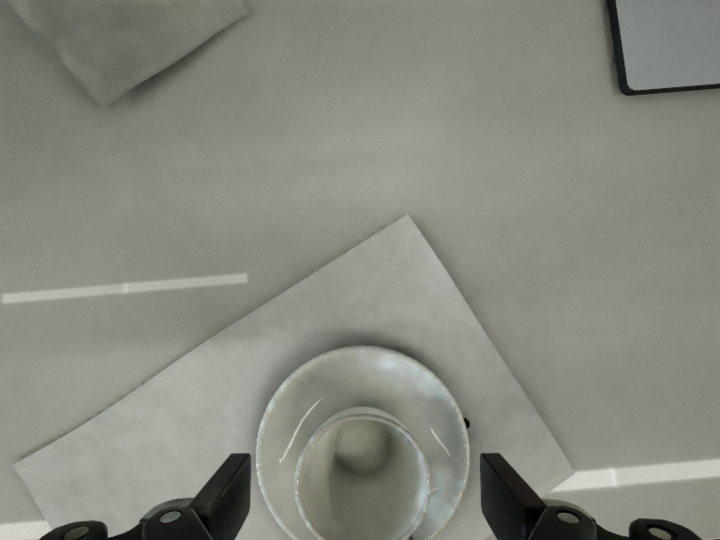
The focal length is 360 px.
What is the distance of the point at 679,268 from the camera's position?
22.8 centimetres

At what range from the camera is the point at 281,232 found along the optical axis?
0.23m

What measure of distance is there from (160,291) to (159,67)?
0.14 meters

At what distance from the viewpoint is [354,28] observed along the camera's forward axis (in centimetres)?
23.8

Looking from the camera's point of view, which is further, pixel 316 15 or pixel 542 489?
pixel 316 15

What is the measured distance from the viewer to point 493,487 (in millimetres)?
120

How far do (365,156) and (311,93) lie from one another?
0.06m

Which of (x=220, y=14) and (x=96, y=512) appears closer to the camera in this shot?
(x=96, y=512)

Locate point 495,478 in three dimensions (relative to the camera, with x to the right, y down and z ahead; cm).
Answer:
(4.5, 6.9, 11.8)

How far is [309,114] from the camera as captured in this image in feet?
0.77

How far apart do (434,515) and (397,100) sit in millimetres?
251

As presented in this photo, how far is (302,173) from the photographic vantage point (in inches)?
9.10

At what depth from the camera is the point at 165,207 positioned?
0.753ft

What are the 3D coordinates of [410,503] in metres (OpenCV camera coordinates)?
(0.024, 0.114, 0.174)

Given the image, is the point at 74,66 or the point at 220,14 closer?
the point at 74,66

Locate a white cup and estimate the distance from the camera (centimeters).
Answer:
(386, 495), 19.0 centimeters

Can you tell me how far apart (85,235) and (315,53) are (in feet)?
0.62

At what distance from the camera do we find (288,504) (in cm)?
20.1
